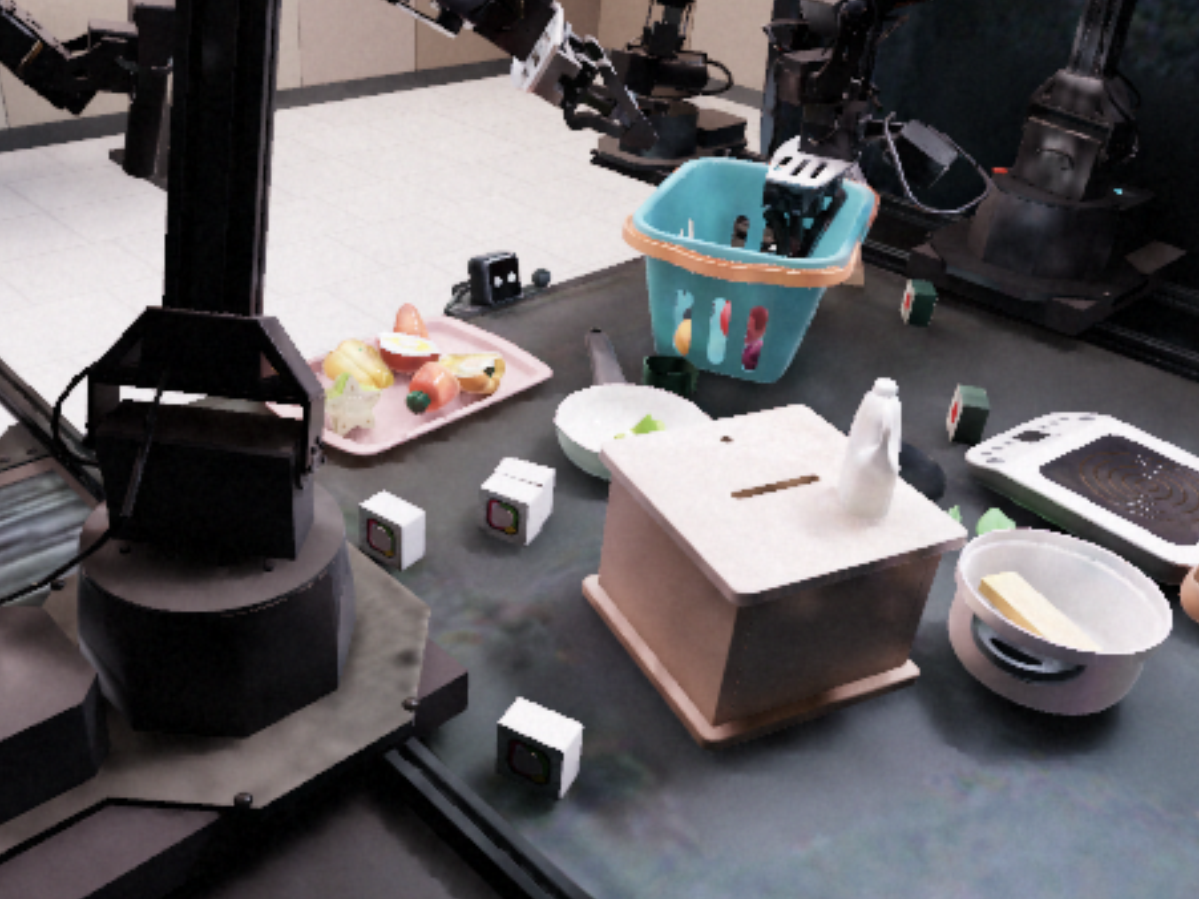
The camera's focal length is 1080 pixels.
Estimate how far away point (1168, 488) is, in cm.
78.0
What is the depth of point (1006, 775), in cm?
58.2
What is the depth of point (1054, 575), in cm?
68.5
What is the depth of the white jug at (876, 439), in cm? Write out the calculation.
Real size ≈ 7.5 cm
Edges: (859, 518), (889, 380)
Apparent size = √((889 - 859)² + (518 - 380)²) = 141 px
Depth = focal length × real size / apparent size = 1080 × 7.5 / 141 = 57.4 cm
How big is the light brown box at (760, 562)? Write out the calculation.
Real size ≈ 20.2 cm
Edges: (601, 616), (934, 505)
Apparent size = √((934 - 601)² + (616 - 505)²) = 351 px
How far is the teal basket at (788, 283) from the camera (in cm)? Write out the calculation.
Real size ≈ 16.1 cm
Edges: (630, 246), (829, 285)
Apparent size = √((829 - 630)² + (285 - 246)²) = 203 px
Depth = focal length × real size / apparent size = 1080 × 16.1 / 203 = 85.7 cm
